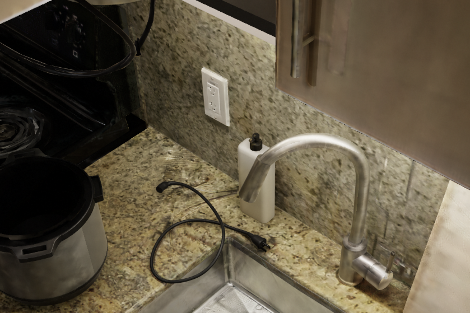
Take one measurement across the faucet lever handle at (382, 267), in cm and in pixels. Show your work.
Physical span ≈ 4.2 cm
Endpoints: (377, 262), (392, 278)
Span in pixels = √((392 - 377)² + (278 - 262)²) = 22 px
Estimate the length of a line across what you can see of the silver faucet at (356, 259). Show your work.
Physical span ≈ 7.2 cm
Endpoints: (340, 258), (377, 262)
Span in pixels = √((377 - 340)² + (262 - 258)²) = 37 px
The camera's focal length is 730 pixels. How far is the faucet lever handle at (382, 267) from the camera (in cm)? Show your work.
Depth = focal length · physical span / span in pixels = 730 · 4.2 / 22 = 139.4 cm
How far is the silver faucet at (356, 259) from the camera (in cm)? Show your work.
Depth = focal length · physical span / span in pixels = 730 · 7.2 / 37 = 142.1 cm
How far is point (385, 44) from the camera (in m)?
0.72
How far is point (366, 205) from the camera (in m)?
1.28
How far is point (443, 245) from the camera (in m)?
1.20
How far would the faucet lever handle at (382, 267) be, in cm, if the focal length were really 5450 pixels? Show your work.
Depth = focal length · physical span / span in pixels = 5450 · 4.2 / 22 = 1040.5 cm
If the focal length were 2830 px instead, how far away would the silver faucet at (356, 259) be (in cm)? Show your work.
Depth = focal length · physical span / span in pixels = 2830 · 7.2 / 37 = 550.7 cm
